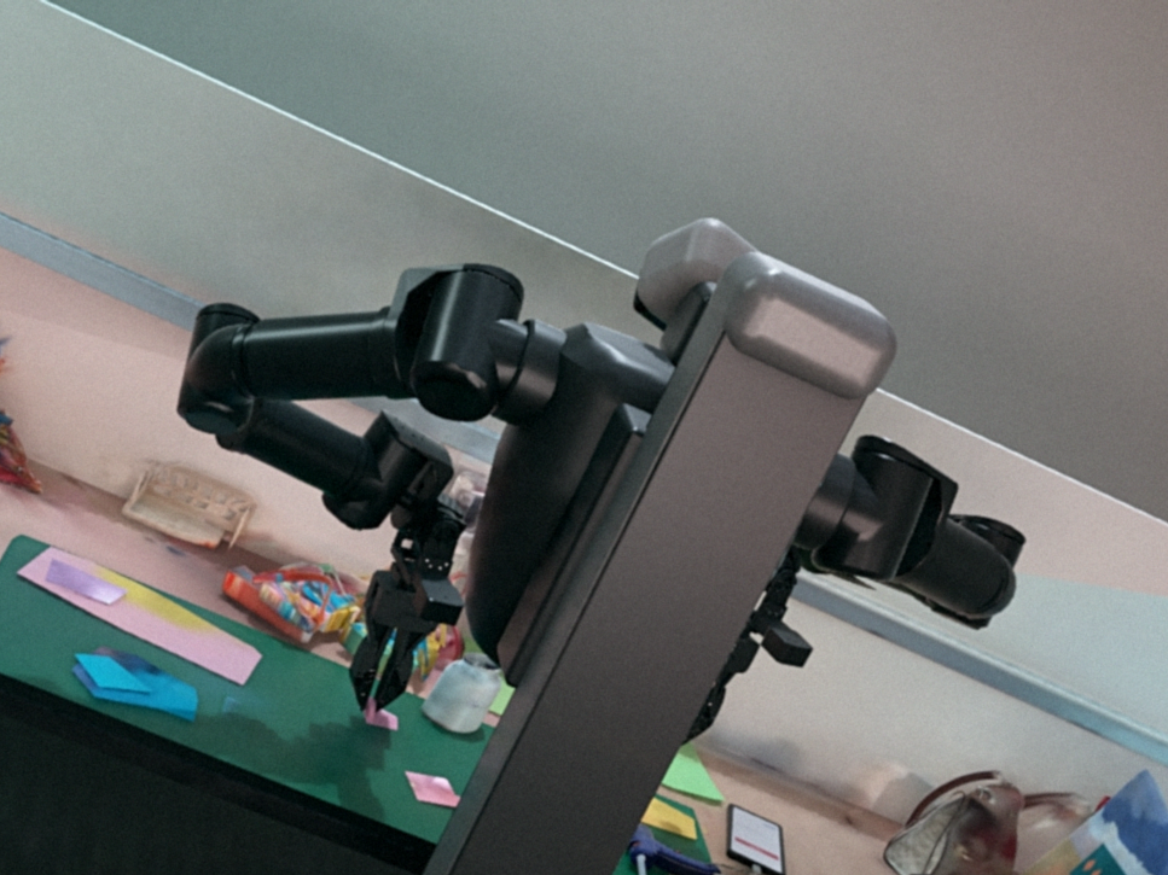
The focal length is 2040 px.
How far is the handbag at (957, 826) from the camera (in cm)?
277.4
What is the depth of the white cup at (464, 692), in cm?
266.2
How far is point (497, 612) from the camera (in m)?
2.011
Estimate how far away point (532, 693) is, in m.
1.875
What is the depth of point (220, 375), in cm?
204.8
